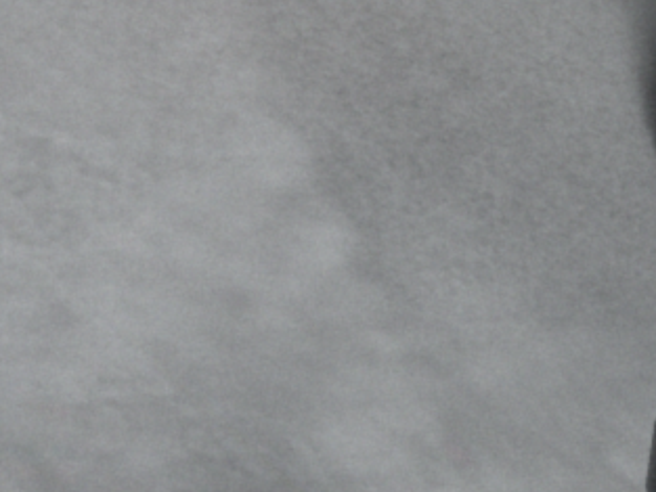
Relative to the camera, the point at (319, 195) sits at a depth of 32.9 cm.
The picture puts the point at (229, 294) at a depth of 29.9 cm.
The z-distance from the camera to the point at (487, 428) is 30.1 cm.
